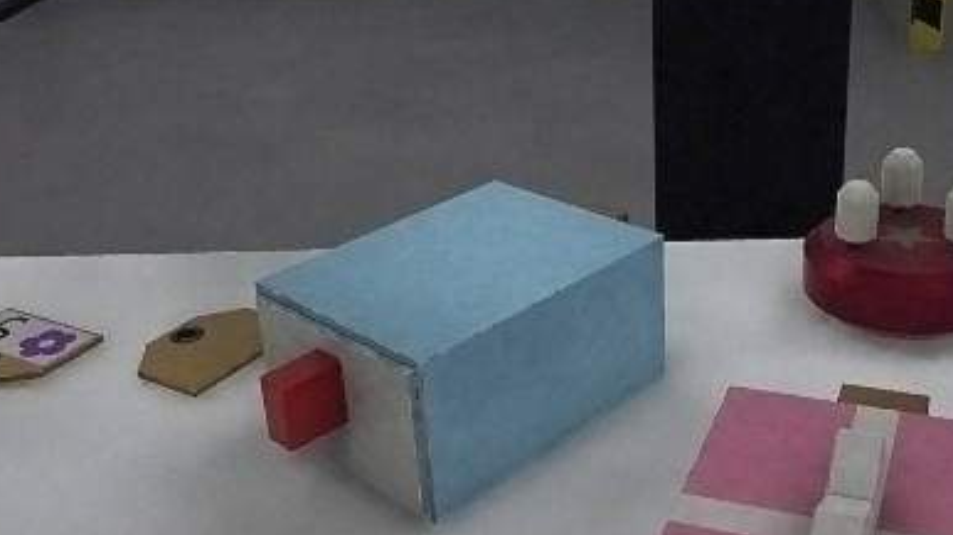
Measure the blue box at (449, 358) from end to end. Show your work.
Actual size: about 13.5 cm
Edges: (268, 435), (664, 269)
Size in pixels = sqrt((664 - 268)^2 + (435 - 269)^2) = 429 px
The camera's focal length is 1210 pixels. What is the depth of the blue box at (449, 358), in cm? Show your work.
Distance from the camera = focal length * actual size / size in pixels = 1210 * 13.5 / 429 = 38.1 cm
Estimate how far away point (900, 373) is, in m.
0.410
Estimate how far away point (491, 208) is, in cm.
41.9
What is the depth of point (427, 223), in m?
0.410
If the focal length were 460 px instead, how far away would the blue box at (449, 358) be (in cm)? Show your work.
Distance from the camera = focal length * actual size / size in pixels = 460 * 13.5 / 429 = 14.5 cm
